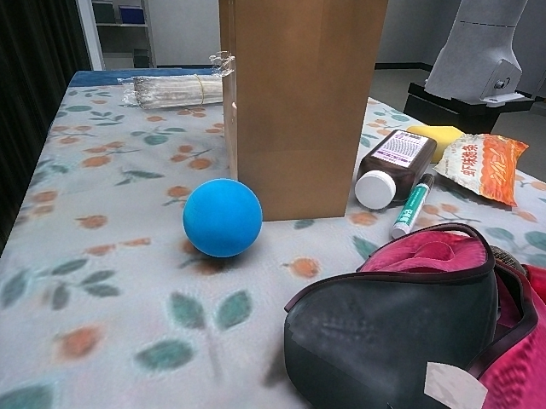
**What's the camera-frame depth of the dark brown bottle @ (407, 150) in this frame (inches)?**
Roughly 14.6 inches

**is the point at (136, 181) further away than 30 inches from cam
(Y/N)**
N

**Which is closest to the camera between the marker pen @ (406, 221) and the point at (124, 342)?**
The point at (124, 342)

